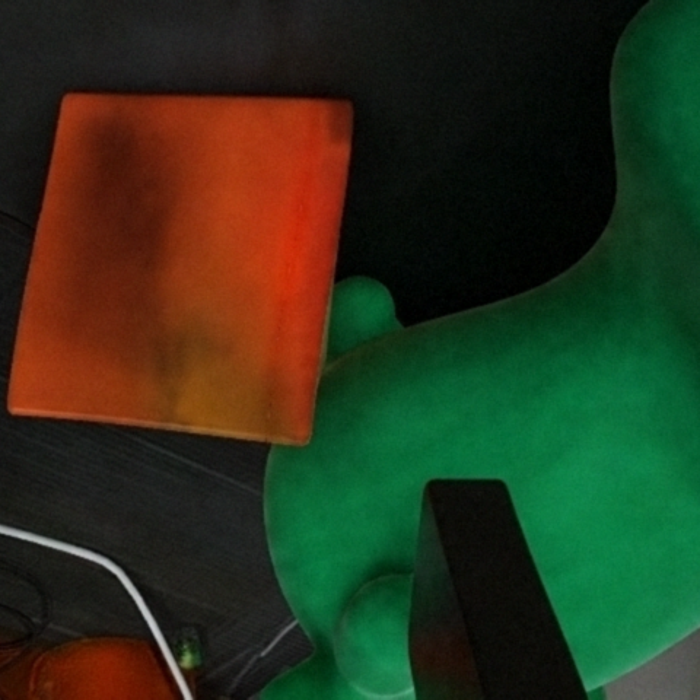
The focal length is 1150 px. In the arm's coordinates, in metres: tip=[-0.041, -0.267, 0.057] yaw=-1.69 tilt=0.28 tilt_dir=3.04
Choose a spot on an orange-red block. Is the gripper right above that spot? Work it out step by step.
Orange-red block: at (219, 219)
Where the gripper would land: (157, 111)
Gap right in the picture ≈ 0.009 m
Gap up in the picture ≈ -0.008 m
Picture right, in the arm's axes = (cos(yaw), sin(yaw)) = (cos(-1.69), sin(-1.69)) = (-0.119, -0.993)
Picture up, in the arm's axes = (-sin(yaw), cos(yaw)) = (0.993, -0.119)
Move = gap right * picture right + gap up * picture up = 0.009 * (-0.119, -0.993) + (-0.008) * (0.993, -0.119) = (-0.009, -0.008) m
Goal = tip + move = (-0.041, -0.267) + (-0.009, -0.008) = (-0.050, -0.275) m
Length of the move = sqrt((-0.009)^2 + (-0.008)^2) = 0.012 m
Lined up (within 0.02 m)? 0.012 < 0.02, so yes
